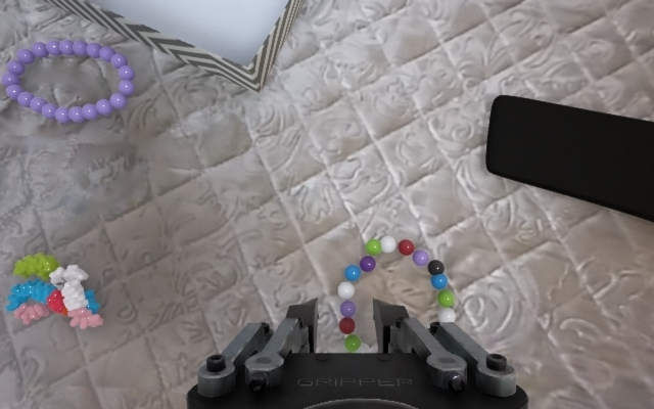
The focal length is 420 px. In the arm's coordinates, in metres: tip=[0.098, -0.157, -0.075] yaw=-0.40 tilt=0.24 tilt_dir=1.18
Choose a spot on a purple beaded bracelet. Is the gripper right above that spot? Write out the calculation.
Purple beaded bracelet: at (29, 58)
Spot straight below the gripper: (344, 301)
Gap right in the image ≈ -0.200 m
Gap up in the image ≈ 0.151 m
Image right, in the arm's axes = (cos(yaw), sin(yaw)) = (cos(-0.40), sin(-0.40)) = (0.921, -0.389)
Image up, in the arm's axes = (-sin(yaw), cos(yaw)) = (0.389, 0.921)
Move = gap right * image right + gap up * image up = -0.200 * (0.921, -0.389) + 0.151 * (0.389, 0.921) = (-0.125, 0.217) m
Target = tip + move = (0.098, -0.157) + (-0.125, 0.217) = (-0.027, 0.060) m
Distance to move = sqrt((-0.125)^2 + 0.217^2) = 0.250 m
Lined up (within 0.02 m)? 0.250 >= 0.02, so no
